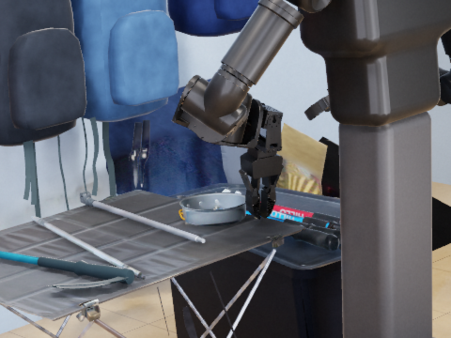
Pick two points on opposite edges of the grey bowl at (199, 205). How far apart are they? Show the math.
Actual span ≈ 14.7 cm
Opposite edges: (182, 209), (245, 209)
Span in pixels = 245 − 182 = 63 px
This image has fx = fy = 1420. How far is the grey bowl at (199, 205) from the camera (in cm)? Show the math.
Distance = focal length × actual span ÷ span in pixels = 1420 × 14.7 ÷ 63 = 331.3 cm
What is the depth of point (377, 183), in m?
2.972
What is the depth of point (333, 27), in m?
2.867
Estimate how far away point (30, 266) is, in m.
3.053
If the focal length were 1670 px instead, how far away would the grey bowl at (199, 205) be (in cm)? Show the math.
Distance = focal length × actual span ÷ span in pixels = 1670 × 14.7 ÷ 63 = 389.7 cm
